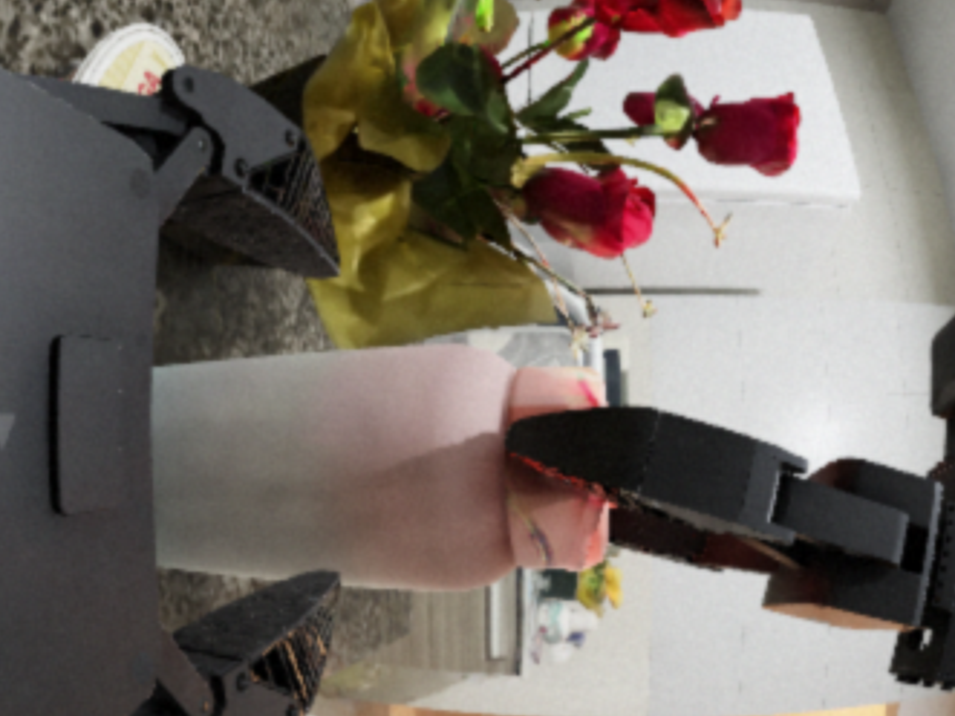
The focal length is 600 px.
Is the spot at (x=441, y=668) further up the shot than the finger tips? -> No.
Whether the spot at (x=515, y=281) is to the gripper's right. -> Yes.
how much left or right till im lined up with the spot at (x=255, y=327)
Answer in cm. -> 18.2 cm left.
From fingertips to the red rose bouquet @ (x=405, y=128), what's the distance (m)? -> 0.153 m.
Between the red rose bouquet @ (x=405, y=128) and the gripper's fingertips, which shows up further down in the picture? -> The gripper's fingertips.
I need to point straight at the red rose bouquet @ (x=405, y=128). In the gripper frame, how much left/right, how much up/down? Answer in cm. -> 0.4 cm left, 14.1 cm up.
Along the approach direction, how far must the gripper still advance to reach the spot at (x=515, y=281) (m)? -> 0.098 m.
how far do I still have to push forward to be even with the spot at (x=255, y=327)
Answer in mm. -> 211 mm.
